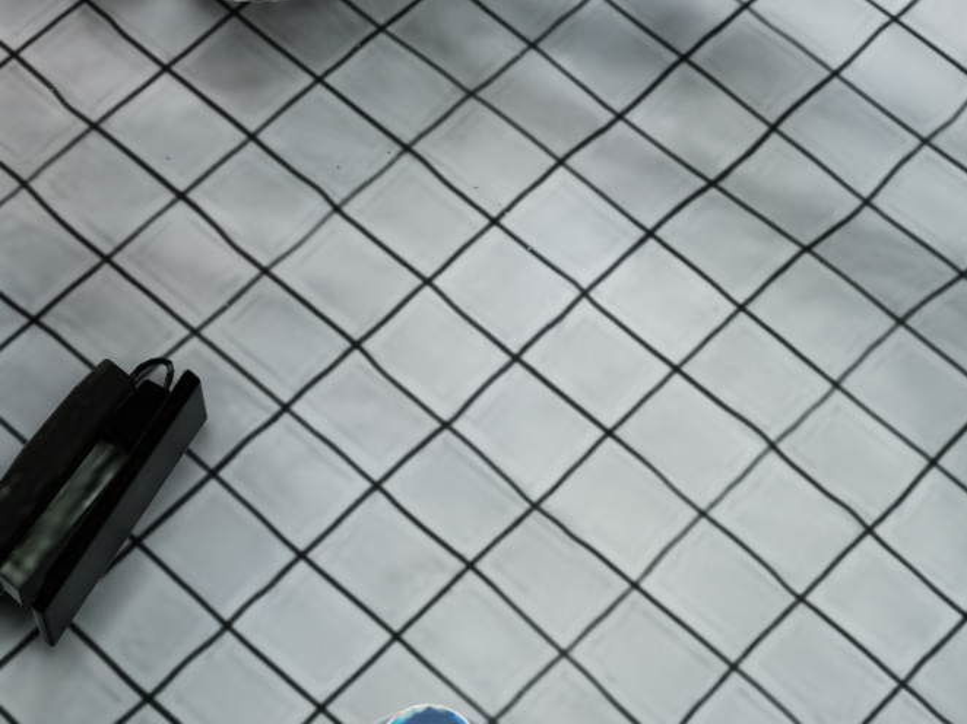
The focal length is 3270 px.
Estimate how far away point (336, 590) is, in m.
1.20
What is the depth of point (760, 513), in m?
1.22
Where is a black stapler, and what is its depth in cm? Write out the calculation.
Position in the image: (94, 434)
Opposite edges: (25, 445), (138, 520)
Size in the image = √((138 - 25)² + (520 - 445)²) = 136 px
True size ≈ 5.0 cm
Depth = focal length × true size / size in the image = 3270 × 5.0 / 136 = 120.2 cm
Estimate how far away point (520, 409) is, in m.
1.24
